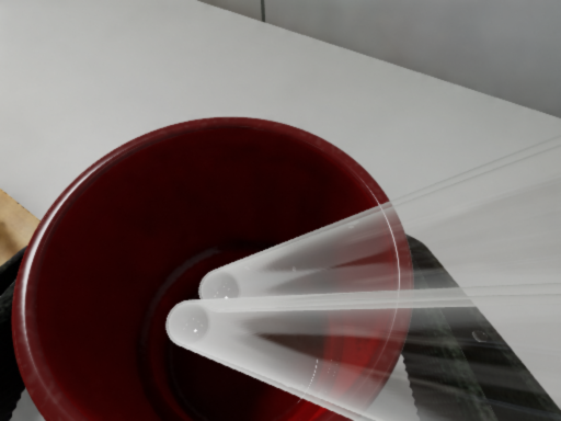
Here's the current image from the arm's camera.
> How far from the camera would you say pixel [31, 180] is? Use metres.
About 0.222 metres.
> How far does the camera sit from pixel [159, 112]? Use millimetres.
The camera is 256 millimetres from pixel [159, 112].
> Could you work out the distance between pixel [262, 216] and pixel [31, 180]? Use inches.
About 6.8 inches.
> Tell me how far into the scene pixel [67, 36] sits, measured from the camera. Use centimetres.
Its depth is about 30.9 centimetres.
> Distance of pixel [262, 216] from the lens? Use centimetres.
Looks like 13.2 centimetres.
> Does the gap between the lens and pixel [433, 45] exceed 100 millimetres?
Yes
